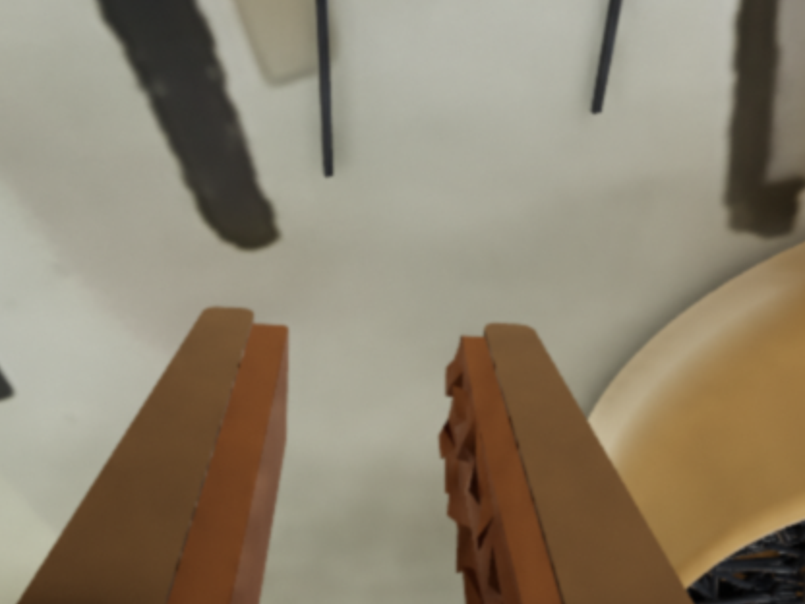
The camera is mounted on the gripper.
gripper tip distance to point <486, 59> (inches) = 2.3
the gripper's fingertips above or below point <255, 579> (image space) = above
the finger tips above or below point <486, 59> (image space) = below
